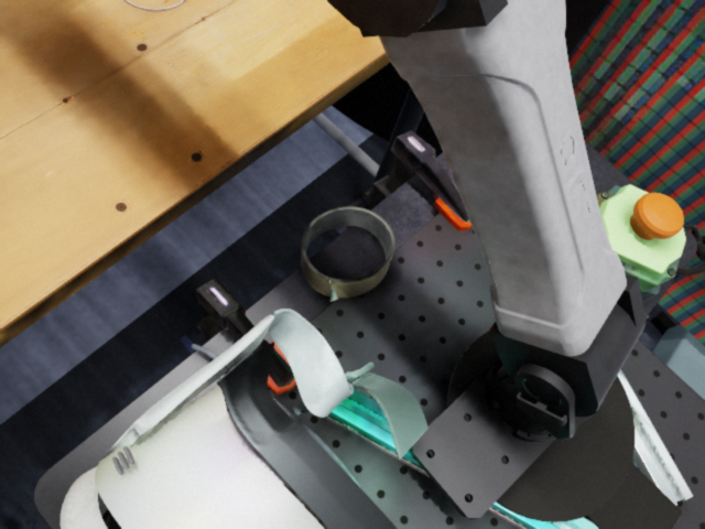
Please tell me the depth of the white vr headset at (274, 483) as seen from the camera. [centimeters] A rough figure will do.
28
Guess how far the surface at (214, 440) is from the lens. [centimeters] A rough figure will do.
29
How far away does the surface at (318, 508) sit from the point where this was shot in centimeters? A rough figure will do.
28
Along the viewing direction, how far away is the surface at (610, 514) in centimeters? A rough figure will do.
47
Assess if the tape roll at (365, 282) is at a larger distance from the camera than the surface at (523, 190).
yes
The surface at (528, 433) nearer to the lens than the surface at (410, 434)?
no
